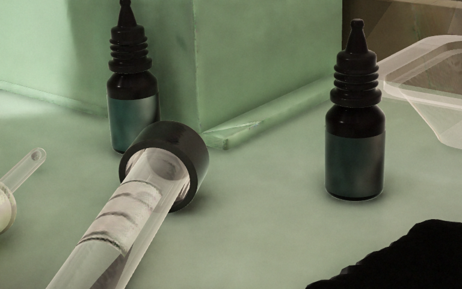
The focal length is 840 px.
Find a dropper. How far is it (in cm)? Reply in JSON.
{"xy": [27, 169], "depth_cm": 34.2}
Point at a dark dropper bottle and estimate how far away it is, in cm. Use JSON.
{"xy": [124, 105], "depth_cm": 36.9}
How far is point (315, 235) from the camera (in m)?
0.303
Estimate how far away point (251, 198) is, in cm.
33.3
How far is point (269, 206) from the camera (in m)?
0.326
